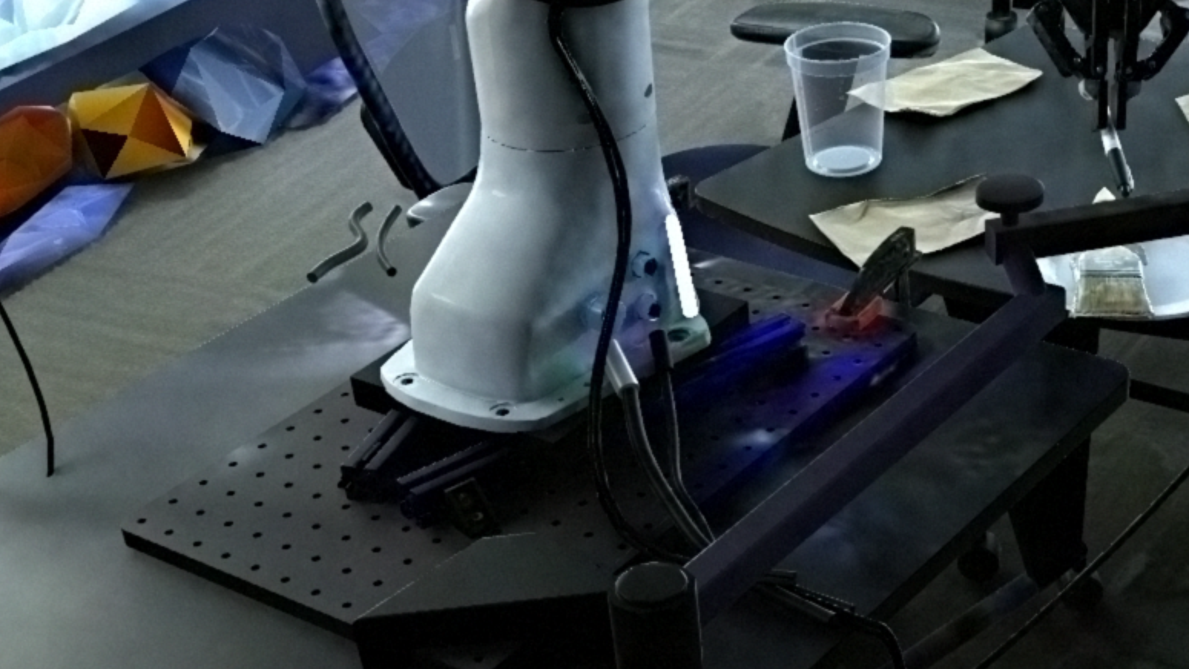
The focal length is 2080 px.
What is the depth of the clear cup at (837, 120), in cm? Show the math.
Physical size ≈ 13.6 cm
Opposite edges: (837, 23), (837, 176)
Size in pixels = 176 − 23 = 153 px
Depth = focal length × physical size ÷ size in pixels = 2080 × 13.6 ÷ 153 = 184.9 cm
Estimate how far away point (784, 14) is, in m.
2.47
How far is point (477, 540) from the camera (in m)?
1.20
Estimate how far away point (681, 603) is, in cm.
89.0
